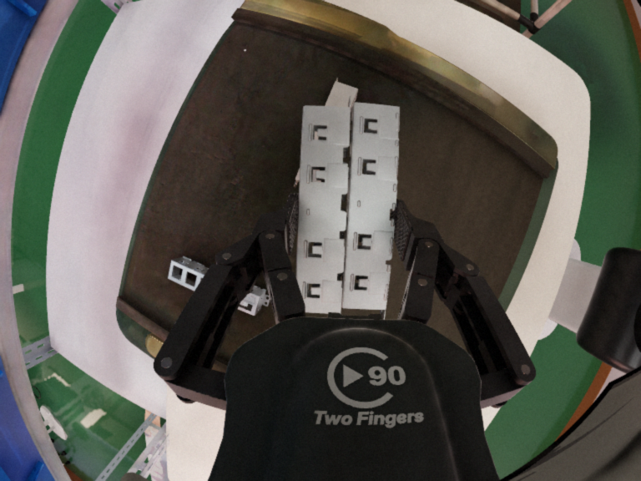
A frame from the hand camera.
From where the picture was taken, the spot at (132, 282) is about 352 mm away.
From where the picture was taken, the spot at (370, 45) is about 291 mm away.
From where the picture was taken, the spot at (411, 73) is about 286 mm away.
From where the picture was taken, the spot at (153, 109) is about 438 mm away.
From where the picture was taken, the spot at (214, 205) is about 331 mm away.
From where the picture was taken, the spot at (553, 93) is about 315 mm away.
